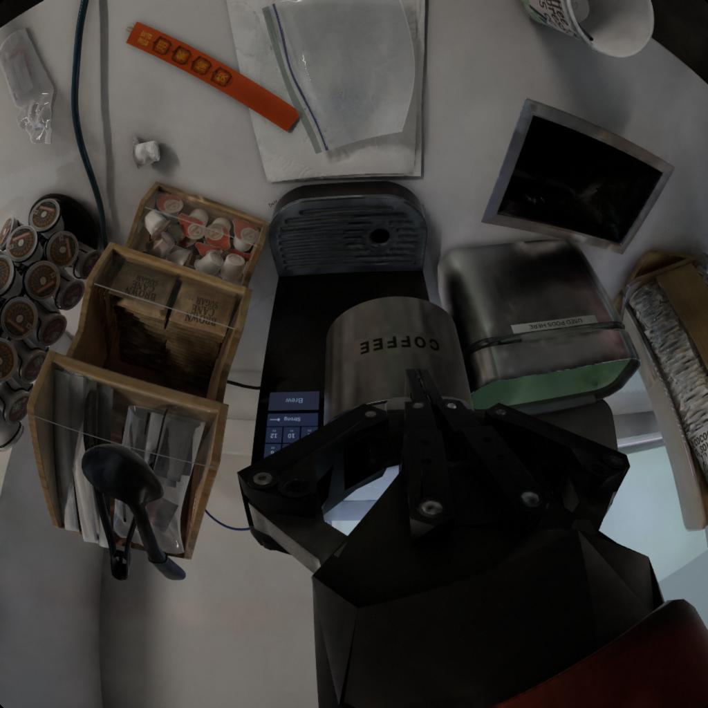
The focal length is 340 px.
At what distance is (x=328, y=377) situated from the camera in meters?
0.266

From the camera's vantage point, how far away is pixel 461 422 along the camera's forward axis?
0.373ft

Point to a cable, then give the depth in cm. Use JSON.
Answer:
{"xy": [79, 136], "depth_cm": 25.2}

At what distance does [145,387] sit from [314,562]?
0.761 feet

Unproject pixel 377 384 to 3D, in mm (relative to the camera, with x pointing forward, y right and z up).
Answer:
(224, 16, -20)

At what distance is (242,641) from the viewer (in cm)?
61.9

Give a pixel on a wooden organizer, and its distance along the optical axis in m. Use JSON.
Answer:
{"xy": [180, 420], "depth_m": 0.251}

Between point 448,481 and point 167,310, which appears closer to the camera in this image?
point 448,481

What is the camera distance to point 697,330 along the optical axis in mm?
357

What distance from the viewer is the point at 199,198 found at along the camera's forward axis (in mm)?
378

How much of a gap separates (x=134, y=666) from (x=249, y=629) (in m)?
0.381

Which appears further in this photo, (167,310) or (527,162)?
(527,162)

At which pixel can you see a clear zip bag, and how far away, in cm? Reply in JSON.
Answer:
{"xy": [325, 48], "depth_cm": 23.2}

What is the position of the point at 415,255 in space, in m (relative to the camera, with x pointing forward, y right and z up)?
(0.429, 0.080, 0.128)

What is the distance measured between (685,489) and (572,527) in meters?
0.587

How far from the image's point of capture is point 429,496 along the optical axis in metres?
0.076

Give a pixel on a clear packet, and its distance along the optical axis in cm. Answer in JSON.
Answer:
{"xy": [41, 134], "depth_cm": 22.5}

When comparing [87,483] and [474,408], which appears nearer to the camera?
[87,483]

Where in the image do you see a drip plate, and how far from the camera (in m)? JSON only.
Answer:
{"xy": [383, 220], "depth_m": 0.385}

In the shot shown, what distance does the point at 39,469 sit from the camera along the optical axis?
0.203 m

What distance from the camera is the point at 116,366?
381mm
